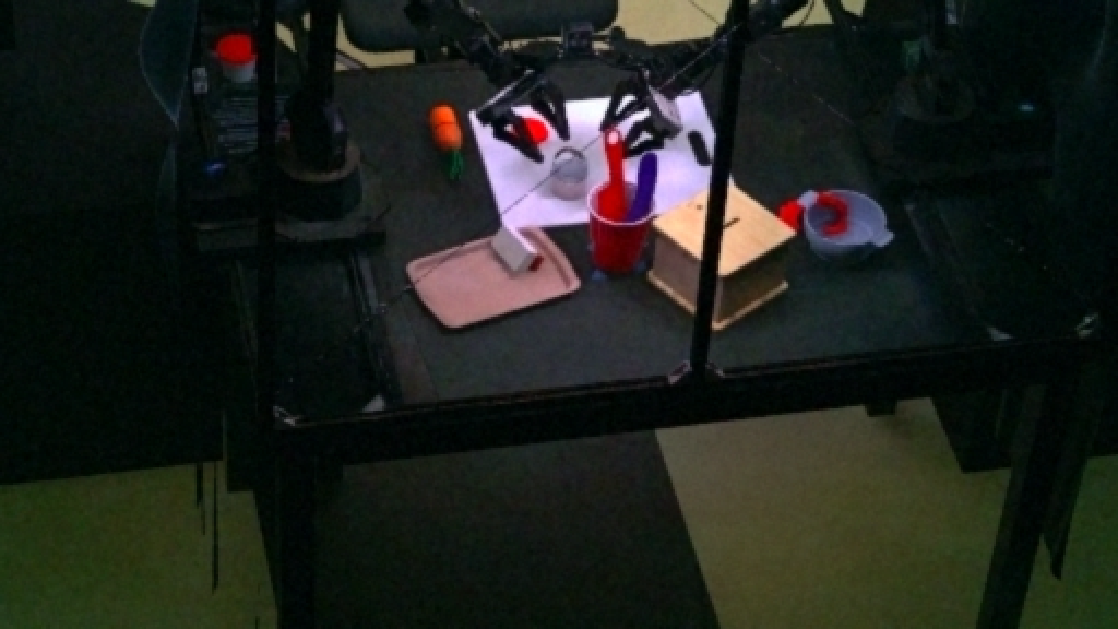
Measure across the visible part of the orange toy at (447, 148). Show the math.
Physical size: about 8.2 cm
Edges: (446, 124), (450, 176)
Size in the image = sqrt((450 - 446)^2 + (176 - 124)^2) = 52 px
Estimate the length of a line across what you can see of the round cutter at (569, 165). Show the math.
Physical size: about 8.2 cm
Edges: (569, 146), (569, 200)
Size in the image = 200 - 146 = 54 px
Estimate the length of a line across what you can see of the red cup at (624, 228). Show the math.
Physical size: about 8.2 cm
Edges: (589, 222), (646, 232)
Size in the image = sqrt((646 - 589)^2 + (232 - 222)^2) = 58 px
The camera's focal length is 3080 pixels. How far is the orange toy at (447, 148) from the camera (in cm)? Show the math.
Distance from the camera = focal length * physical size / size in the image = 3080 * 8.2 / 52 = 485.7 cm
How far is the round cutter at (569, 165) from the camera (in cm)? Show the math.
Distance from the camera = focal length * physical size / size in the image = 3080 * 8.2 / 54 = 467.7 cm
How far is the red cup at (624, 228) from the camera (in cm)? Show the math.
Distance from the camera = focal length * physical size / size in the image = 3080 * 8.2 / 58 = 435.4 cm
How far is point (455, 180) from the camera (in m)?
4.597
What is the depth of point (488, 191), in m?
4.583
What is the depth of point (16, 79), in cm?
496.8
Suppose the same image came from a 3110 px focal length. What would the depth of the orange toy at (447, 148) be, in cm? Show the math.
Distance from the camera = focal length * physical size / size in the image = 3110 * 8.2 / 52 = 490.4 cm
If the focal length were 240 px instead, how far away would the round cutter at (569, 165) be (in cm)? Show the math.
Distance from the camera = focal length * physical size / size in the image = 240 * 8.2 / 54 = 36.4 cm
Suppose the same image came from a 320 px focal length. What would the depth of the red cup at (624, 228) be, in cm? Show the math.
Distance from the camera = focal length * physical size / size in the image = 320 * 8.2 / 58 = 45.2 cm
